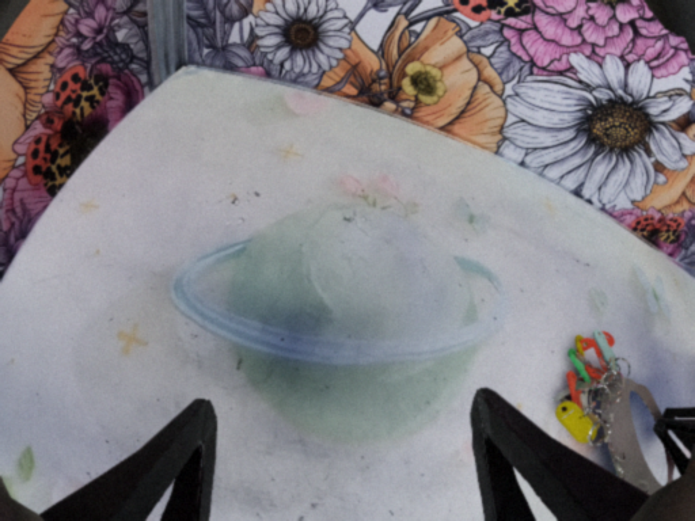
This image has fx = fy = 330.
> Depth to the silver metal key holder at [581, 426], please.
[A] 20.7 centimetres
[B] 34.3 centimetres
[A] 20.7 centimetres
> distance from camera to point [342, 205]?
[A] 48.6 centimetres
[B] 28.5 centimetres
[B] 28.5 centimetres
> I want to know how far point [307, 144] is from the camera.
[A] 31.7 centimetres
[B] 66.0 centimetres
[A] 31.7 centimetres
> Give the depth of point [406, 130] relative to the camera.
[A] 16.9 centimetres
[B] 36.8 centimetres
[B] 36.8 centimetres
